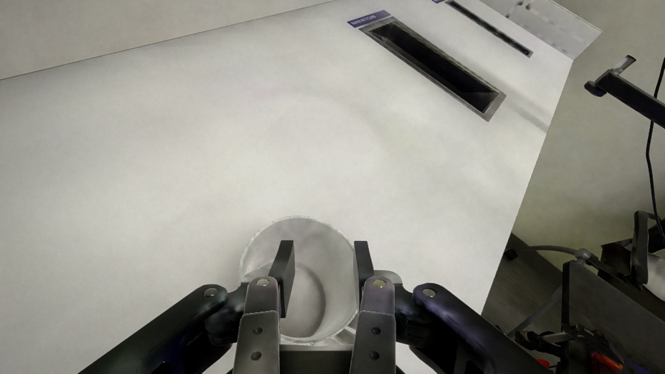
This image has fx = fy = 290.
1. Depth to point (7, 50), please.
0.317 m.
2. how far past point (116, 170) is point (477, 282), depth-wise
0.059 m.
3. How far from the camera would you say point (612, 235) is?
1.275 m.
